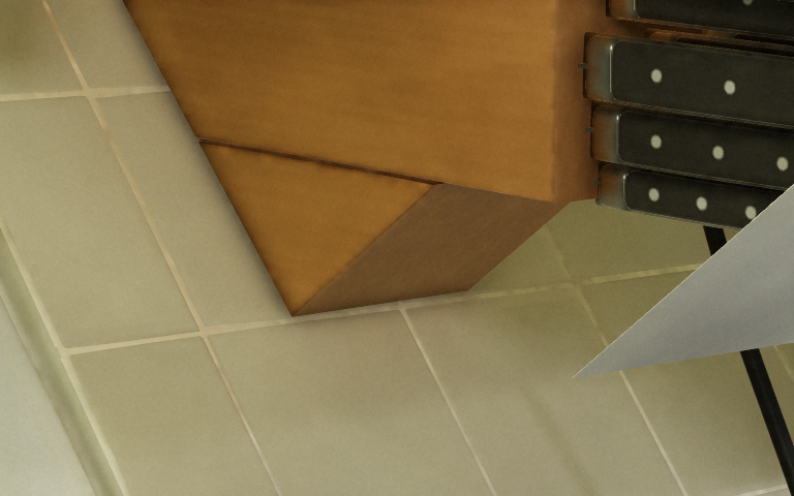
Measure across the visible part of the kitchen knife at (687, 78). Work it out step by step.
Actual span ≈ 2.5 cm
Edges: (683, 113), (692, 44)
Span in pixels = √((692 − 683)² + (113 − 44)²) = 70 px
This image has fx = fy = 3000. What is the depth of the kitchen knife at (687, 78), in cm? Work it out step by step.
Depth = focal length × actual span ÷ span in pixels = 3000 × 2.5 ÷ 70 = 107.1 cm
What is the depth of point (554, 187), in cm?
108.7
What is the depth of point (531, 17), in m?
1.081
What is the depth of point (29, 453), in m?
1.089
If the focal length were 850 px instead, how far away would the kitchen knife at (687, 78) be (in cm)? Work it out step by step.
Depth = focal length × actual span ÷ span in pixels = 850 × 2.5 ÷ 70 = 30.4 cm
